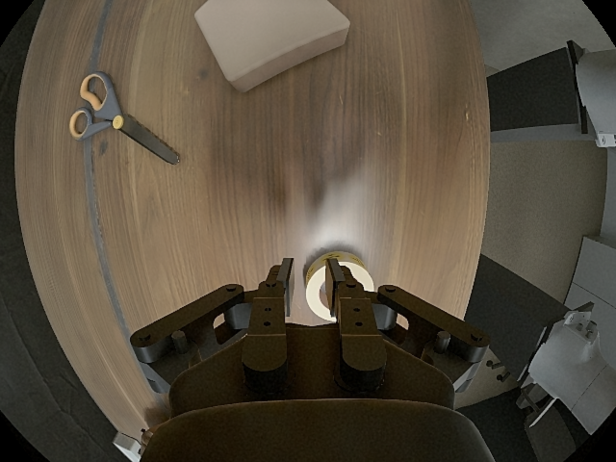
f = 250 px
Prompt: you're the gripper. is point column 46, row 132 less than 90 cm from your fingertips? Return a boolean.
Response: true

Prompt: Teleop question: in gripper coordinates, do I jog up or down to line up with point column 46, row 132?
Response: up

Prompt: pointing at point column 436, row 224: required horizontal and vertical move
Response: 13.2 cm to the right, 1.5 cm up

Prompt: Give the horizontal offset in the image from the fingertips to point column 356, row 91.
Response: 4.4 cm to the right

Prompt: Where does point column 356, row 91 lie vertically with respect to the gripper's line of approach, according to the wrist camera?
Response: 14.1 cm up

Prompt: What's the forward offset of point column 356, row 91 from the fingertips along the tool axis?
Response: approx. 8.2 cm

